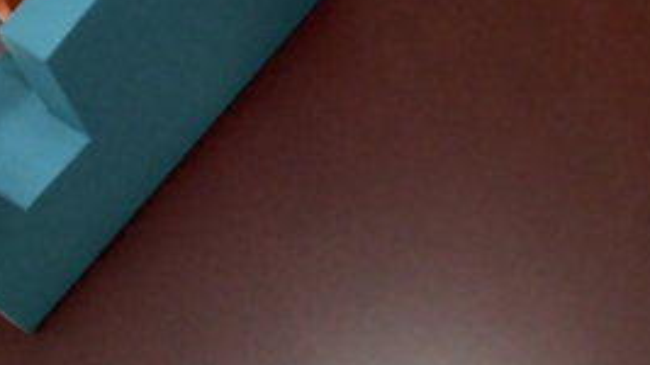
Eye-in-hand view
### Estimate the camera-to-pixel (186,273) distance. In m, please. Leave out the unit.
0.166

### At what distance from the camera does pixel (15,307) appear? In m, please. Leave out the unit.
0.153

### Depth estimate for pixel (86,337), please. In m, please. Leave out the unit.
0.162

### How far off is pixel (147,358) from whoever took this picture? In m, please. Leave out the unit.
0.158

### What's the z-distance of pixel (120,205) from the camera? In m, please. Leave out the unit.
0.165

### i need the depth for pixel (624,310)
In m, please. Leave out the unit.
0.151

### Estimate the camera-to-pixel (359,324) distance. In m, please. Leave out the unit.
0.157

